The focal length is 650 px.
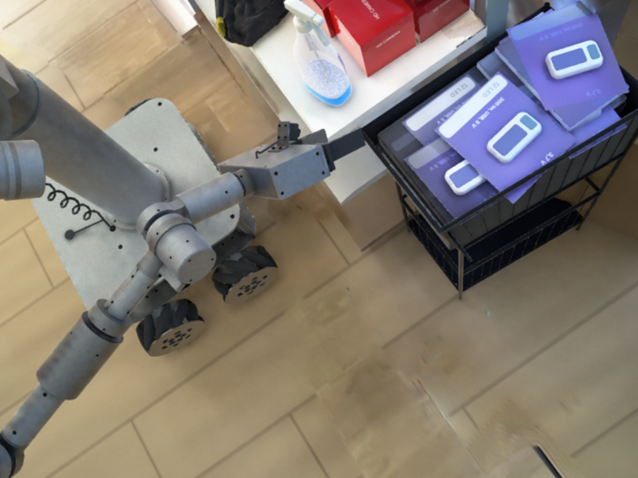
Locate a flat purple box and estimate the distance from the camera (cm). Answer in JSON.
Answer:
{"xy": [565, 35], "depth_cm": 115.8}

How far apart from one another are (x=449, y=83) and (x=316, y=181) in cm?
52.6

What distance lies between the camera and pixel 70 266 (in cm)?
178.3

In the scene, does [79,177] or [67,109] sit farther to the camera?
[79,177]

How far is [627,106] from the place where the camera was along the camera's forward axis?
1182 mm

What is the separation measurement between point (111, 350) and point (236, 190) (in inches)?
9.85

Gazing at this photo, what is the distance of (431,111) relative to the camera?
1.22 metres

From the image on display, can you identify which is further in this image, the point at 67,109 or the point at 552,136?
the point at 67,109

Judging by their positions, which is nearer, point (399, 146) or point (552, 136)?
point (552, 136)

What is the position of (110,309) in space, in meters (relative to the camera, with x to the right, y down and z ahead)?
(-0.251, 0.085, 0.791)

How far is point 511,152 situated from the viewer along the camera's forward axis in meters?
1.12

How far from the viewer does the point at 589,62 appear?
3.678 feet

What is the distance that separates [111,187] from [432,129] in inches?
30.92

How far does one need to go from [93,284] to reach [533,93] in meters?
1.22

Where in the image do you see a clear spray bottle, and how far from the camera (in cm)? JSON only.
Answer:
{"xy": [318, 68], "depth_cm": 108.0}

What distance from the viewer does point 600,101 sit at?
43.85 inches

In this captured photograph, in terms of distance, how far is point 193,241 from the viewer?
0.76 metres

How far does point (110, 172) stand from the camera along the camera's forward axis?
1517 mm

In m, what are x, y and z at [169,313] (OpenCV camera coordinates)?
(-0.412, 0.204, 1.812)

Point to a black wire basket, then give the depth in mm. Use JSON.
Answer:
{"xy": [507, 240], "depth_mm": 1774}
